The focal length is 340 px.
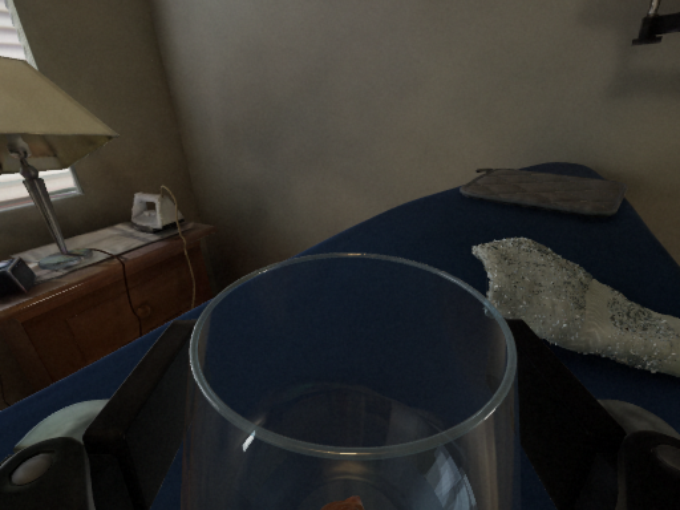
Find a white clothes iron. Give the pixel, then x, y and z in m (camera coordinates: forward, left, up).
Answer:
[145, 219], at (1.224, 0.701, 0.127)

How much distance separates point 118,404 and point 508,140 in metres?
0.90

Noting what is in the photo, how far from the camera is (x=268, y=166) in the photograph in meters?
1.29

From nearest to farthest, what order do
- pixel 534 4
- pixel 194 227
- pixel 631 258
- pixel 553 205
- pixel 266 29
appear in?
pixel 631 258, pixel 553 205, pixel 534 4, pixel 266 29, pixel 194 227

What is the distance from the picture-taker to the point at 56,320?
0.92 metres

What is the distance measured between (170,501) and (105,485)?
12.9 cm

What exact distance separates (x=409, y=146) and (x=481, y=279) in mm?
703

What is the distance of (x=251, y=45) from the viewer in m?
1.12

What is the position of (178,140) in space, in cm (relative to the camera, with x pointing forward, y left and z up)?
(154.0, 73.2, 52.1)

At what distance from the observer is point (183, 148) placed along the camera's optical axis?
1.56 metres

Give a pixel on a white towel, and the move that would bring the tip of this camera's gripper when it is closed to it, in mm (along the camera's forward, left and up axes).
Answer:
[519, 278], offset (120, -117, 7)

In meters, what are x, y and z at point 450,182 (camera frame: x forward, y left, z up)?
(0.909, -0.297, 0.194)

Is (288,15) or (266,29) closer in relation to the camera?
(288,15)

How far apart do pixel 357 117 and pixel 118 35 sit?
1.02 m

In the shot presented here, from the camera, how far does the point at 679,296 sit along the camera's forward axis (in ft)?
0.94

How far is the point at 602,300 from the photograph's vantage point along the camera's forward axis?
240 mm

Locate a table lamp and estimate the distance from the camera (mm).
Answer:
(43, 122), 794 mm

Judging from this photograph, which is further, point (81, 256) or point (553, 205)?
point (81, 256)

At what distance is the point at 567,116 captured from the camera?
0.71 metres

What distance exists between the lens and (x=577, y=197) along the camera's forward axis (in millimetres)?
486
